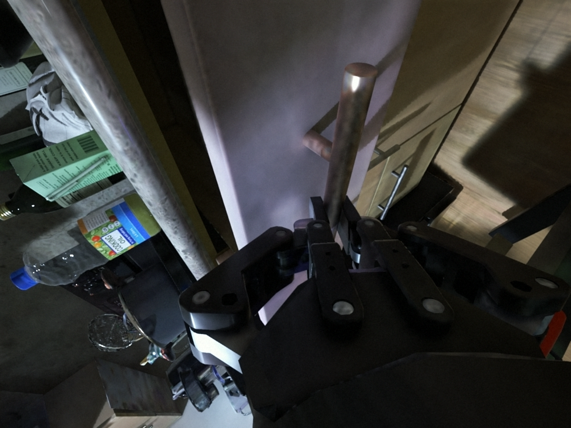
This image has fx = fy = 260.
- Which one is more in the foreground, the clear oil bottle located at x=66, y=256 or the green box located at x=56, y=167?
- the green box
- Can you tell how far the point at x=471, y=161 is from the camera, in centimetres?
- 84.1 centimetres
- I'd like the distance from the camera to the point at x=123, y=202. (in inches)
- 22.5 inches
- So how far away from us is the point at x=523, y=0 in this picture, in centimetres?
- 57.8 centimetres
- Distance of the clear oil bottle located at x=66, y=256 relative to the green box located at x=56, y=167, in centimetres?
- 26.3 centimetres
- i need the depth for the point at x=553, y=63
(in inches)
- 23.3 inches
